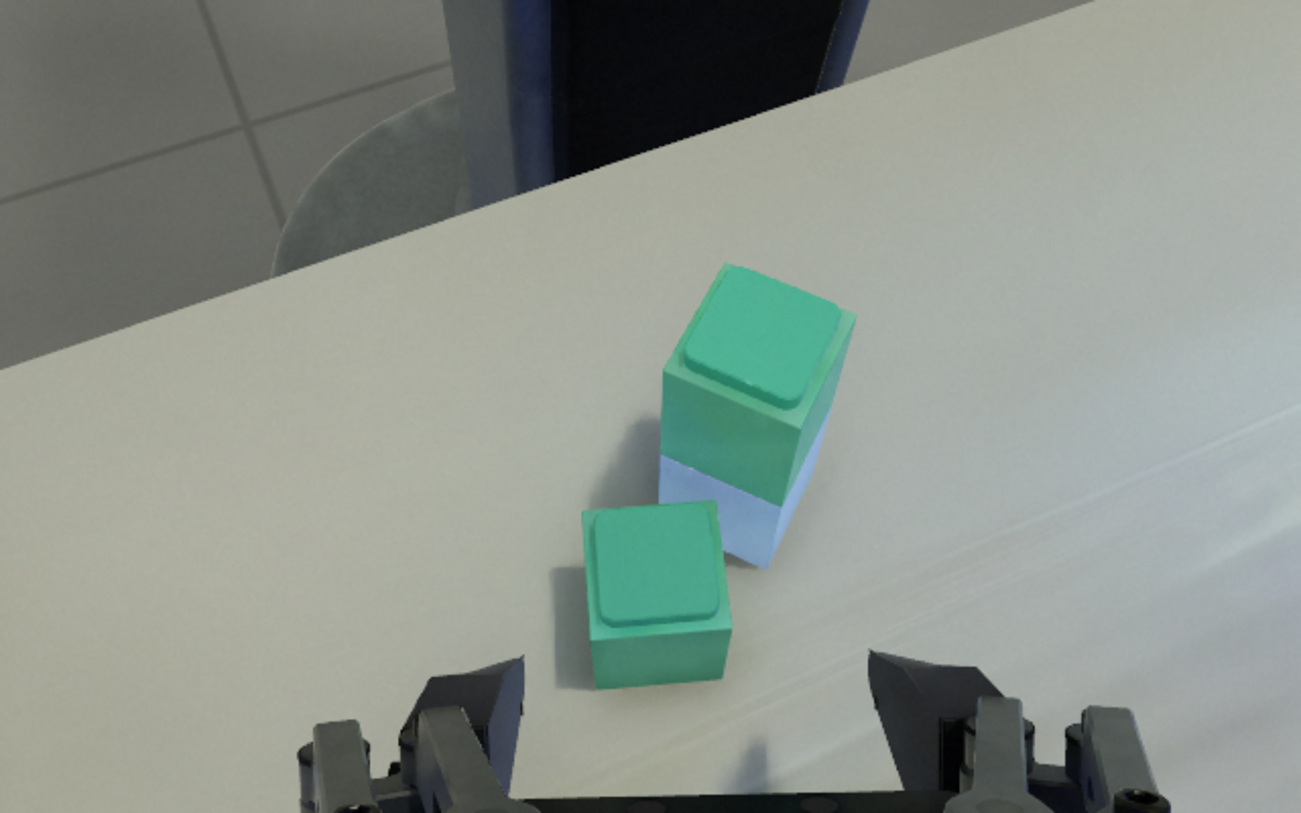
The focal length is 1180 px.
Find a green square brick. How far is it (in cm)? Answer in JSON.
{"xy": [655, 555], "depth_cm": 26.2}
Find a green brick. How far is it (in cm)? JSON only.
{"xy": [783, 393], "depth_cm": 23.8}
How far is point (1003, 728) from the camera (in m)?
0.142
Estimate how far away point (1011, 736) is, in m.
0.140
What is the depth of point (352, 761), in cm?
13.5
